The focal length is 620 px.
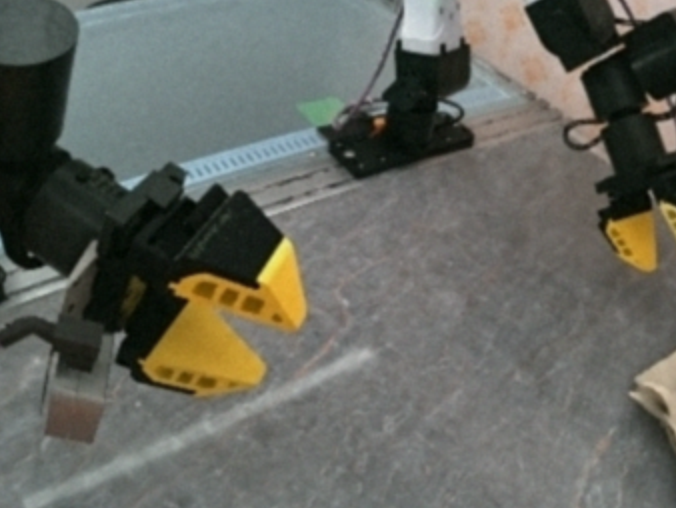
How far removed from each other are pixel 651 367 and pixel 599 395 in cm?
8.0

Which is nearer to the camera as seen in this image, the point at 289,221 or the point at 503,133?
the point at 289,221

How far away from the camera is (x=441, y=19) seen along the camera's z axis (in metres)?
0.633

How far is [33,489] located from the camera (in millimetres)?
402

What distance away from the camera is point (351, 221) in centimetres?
66.2

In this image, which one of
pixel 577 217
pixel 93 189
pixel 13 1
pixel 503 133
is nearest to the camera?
pixel 13 1

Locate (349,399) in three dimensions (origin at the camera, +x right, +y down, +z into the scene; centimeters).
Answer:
(0.9, 12.0, 50.0)

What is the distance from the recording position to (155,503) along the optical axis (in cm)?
41.2

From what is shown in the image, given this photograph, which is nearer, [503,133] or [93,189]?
[93,189]

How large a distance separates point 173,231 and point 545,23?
1.375 ft

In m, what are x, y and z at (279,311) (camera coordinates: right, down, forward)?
(-0.027, 0.026, 0.280)

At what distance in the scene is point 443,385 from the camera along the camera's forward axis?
52.0cm

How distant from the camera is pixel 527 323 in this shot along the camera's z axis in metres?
0.583

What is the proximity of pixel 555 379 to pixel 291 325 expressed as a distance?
34.3 cm

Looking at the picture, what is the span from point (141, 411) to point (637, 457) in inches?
16.76

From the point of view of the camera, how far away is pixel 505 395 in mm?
518

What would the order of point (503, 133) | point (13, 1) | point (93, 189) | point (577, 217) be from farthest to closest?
1. point (503, 133)
2. point (577, 217)
3. point (93, 189)
4. point (13, 1)

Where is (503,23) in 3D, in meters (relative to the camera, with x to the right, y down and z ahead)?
(0.277, -0.388, 0.961)

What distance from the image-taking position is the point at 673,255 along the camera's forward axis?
69.0 centimetres

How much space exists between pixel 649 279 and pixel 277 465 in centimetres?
47.3

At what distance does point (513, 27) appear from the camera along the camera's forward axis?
0.946 meters

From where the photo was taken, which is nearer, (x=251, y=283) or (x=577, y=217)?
(x=251, y=283)

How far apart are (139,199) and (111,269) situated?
34 millimetres
